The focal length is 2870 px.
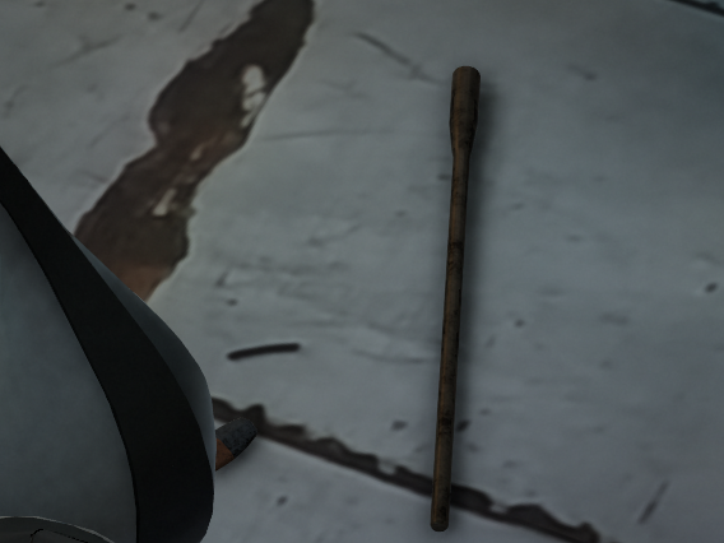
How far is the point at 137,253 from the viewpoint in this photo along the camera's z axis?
4.047 ft

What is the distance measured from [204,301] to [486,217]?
12.8 centimetres

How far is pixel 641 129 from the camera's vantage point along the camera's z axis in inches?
50.10

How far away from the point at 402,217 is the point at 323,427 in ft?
0.388

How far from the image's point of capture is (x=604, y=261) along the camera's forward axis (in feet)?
4.014

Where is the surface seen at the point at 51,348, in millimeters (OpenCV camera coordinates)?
(-77, 19, 711)

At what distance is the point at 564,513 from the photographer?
3.739 feet

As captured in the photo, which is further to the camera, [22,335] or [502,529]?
[502,529]

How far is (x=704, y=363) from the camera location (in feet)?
3.893

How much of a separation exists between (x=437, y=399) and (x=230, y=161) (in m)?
0.161

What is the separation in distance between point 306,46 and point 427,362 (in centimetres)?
19.2

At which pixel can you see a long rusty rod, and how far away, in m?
[465, 116], 1.262 m

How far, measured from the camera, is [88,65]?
1306 mm

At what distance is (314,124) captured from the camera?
127.9 centimetres

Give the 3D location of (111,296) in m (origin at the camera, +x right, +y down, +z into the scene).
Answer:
(-0.063, 0.006, 0.720)

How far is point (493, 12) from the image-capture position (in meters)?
1.322
